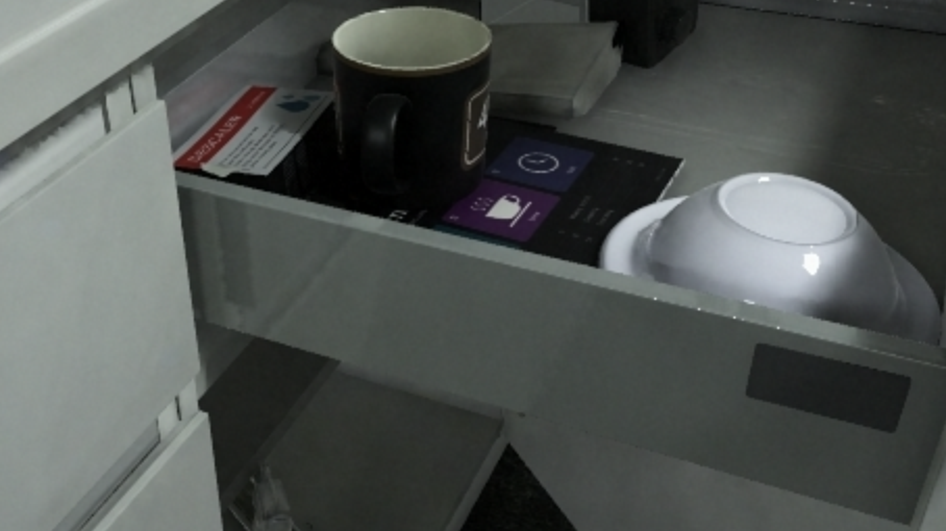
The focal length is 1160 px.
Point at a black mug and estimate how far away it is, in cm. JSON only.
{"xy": [384, 117], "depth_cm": 60.1}
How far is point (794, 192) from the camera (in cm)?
58.5
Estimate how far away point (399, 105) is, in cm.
60.5
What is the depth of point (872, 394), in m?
0.467
